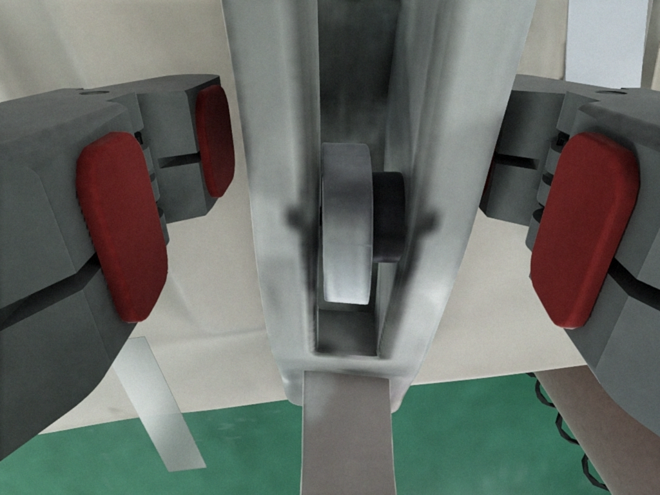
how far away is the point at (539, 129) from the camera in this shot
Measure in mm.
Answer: 95 millimetres
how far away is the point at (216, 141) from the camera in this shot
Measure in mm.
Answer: 115 millimetres
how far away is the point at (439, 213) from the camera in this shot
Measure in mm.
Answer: 94 millimetres
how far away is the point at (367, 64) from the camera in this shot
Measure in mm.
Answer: 132 millimetres
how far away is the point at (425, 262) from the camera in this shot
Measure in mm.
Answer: 105 millimetres
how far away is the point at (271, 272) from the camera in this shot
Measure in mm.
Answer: 112 millimetres
